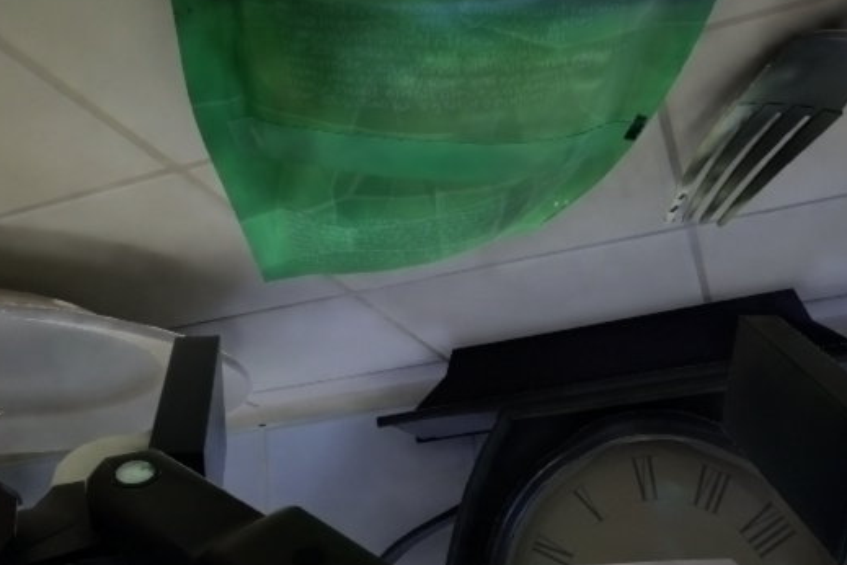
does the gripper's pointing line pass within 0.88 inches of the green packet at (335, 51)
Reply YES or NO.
NO
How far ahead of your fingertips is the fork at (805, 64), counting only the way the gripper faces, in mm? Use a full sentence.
The along-axis distance from the fingertips to the fork at (805, 64) works out to 39 millimeters.
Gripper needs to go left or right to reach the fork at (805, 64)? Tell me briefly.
The fork at (805, 64) is positioned to the gripper's right.
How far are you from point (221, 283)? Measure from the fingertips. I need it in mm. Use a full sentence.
The straight-line distance between the gripper tips and point (221, 283) is 156 millimeters.
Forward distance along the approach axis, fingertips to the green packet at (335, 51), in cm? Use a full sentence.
The forward distance from the fingertips along the gripper's axis to the green packet at (335, 51) is 0.7 centimeters.
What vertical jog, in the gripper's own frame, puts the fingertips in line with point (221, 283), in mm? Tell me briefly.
Shift 44 millimeters down.
